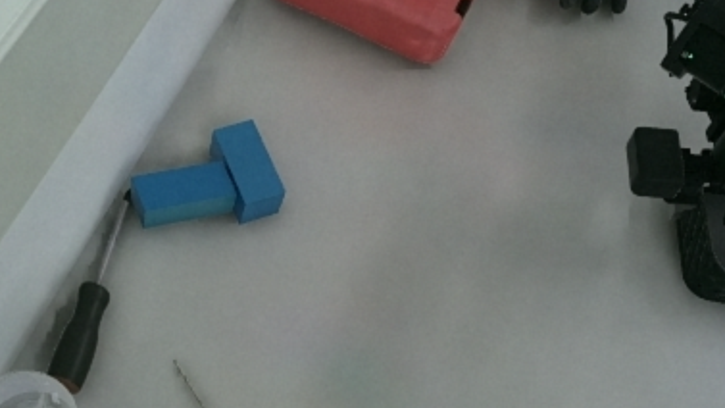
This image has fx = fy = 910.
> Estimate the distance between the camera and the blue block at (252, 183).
796 millimeters
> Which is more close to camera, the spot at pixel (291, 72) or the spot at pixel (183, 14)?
the spot at pixel (183, 14)
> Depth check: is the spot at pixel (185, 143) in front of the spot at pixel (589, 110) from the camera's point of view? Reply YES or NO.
YES
